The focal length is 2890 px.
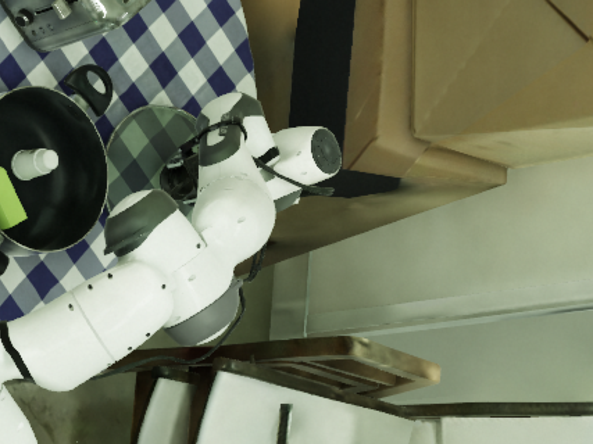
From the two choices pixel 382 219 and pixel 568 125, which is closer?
pixel 568 125

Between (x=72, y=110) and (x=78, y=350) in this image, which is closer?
(x=78, y=350)

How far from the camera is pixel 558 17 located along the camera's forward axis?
4.565 metres

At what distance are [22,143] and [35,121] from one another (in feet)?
0.128

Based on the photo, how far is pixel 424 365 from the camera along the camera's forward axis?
475.5cm

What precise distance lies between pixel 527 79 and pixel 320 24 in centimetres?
41.3

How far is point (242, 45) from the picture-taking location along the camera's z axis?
459.8 cm

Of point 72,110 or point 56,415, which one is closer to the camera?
point 72,110

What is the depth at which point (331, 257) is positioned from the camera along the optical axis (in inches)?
215.05

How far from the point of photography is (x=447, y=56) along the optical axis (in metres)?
4.757

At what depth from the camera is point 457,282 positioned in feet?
17.012

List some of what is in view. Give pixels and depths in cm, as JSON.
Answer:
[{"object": "black pot", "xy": [64, 126], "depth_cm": 429.1}, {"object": "green bottle", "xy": [6, 210], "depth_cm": 421.5}, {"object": "white plastic bottle", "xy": [38, 160], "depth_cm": 422.8}]

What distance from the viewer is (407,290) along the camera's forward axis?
5282 mm

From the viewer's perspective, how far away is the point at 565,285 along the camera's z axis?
4973mm

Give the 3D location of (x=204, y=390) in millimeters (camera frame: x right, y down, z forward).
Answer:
(-153, 282, 4818)

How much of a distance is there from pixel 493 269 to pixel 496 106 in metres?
0.541

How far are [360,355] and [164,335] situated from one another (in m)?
0.845

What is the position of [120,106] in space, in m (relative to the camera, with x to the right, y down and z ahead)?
(-0.270, -0.178, 4.421)
